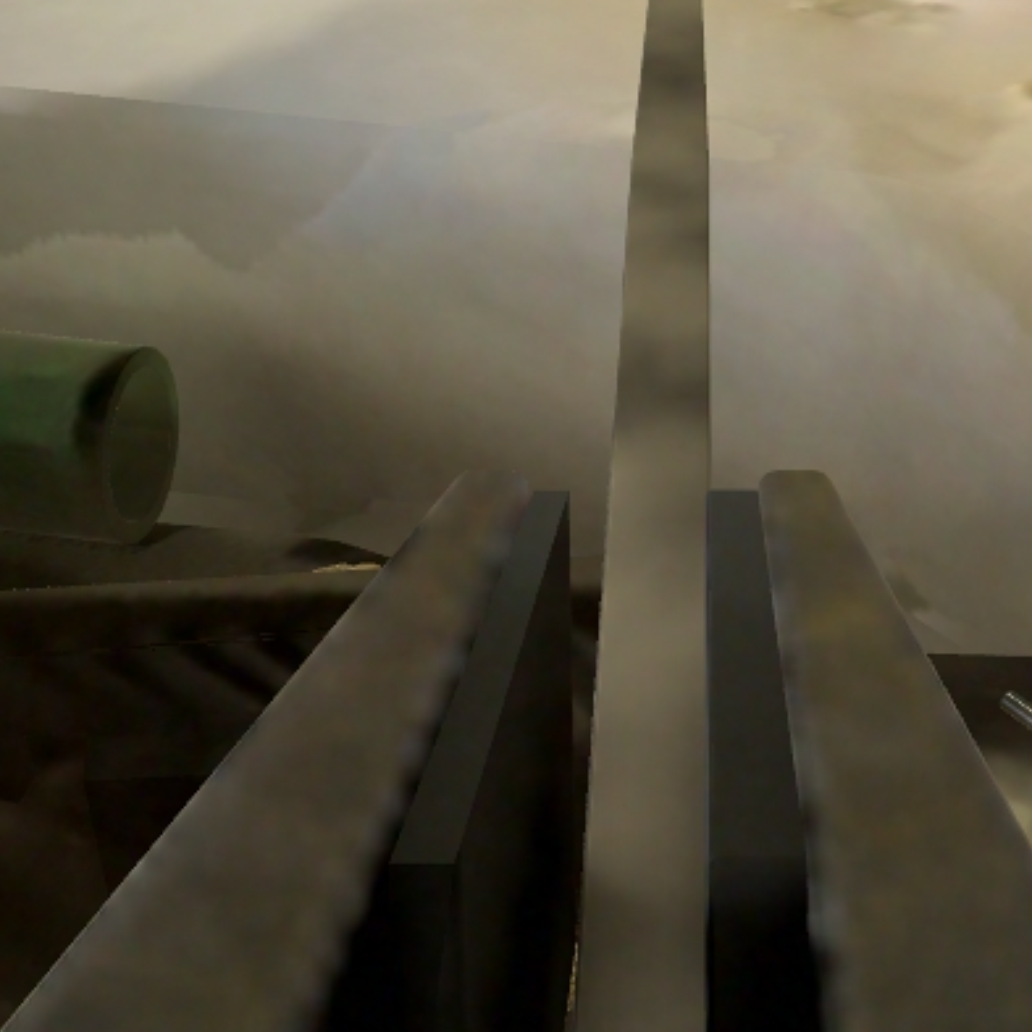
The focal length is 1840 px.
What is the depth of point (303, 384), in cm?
35.2
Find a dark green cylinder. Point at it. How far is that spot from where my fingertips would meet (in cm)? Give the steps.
Where the fingertips would meet: pixel (644, 717), depth: about 10.9 cm
Dark green cylinder: pixel (80, 468), depth: about 31.3 cm
Forward = object depth - fingertip depth = 31.3 - 10.9 = 20.4 cm
Right of the fingertips: about -10.2 cm
Down from the fingertips: about -1.9 cm
Distance = sqrt(forward^2 + right^2 + down^2) = sqrt(20.4^2 + (-10.2)^2 + (-1.9)^2) = 22.9 cm
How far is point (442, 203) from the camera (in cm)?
32.6
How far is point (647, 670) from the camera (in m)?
0.126
